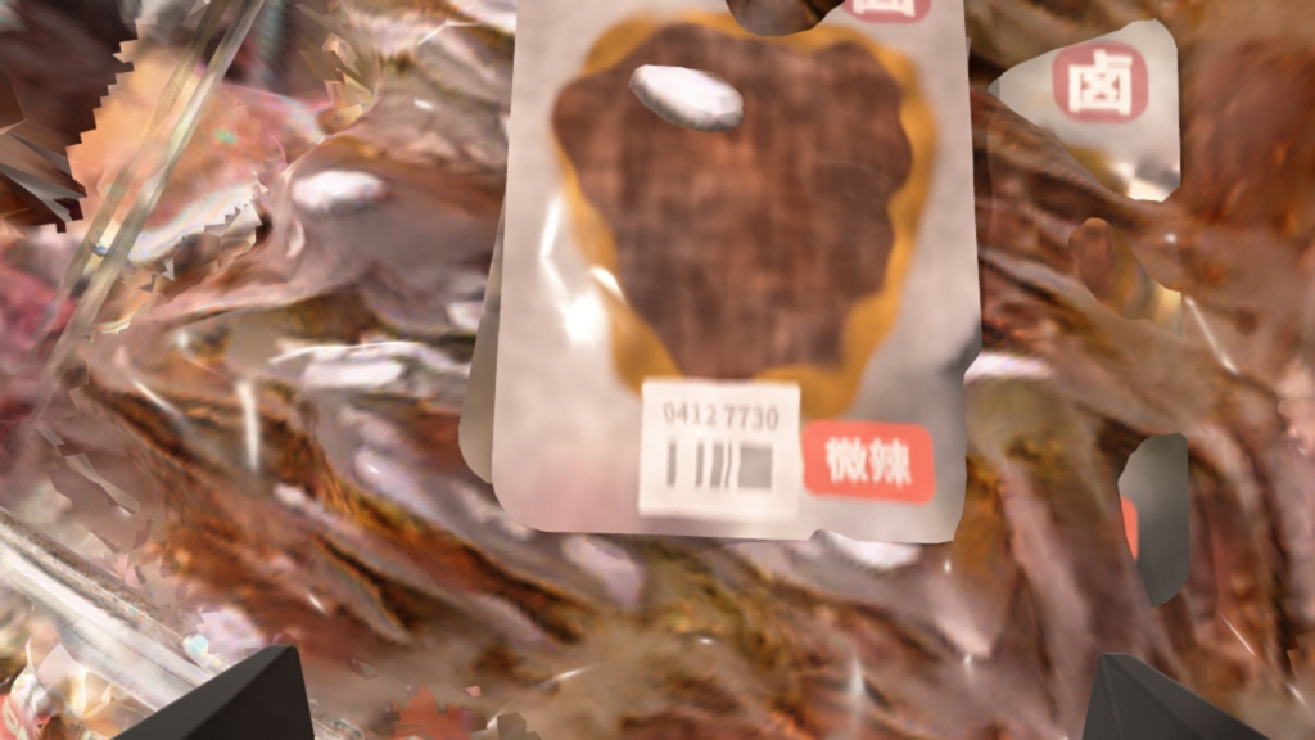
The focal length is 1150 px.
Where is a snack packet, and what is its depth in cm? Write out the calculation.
Pixel: (626, 392)
Edges: (733, 538), (746, 32)
Span in pixels = √((746 − 733)² + (538 − 32)²) = 506 px
Physical span ≈ 8.2 cm
Depth = focal length × physical span / span in pixels = 1150 × 8.2 / 506 = 18.6 cm
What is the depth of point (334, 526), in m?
0.191
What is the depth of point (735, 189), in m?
0.181
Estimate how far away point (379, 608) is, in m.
0.190
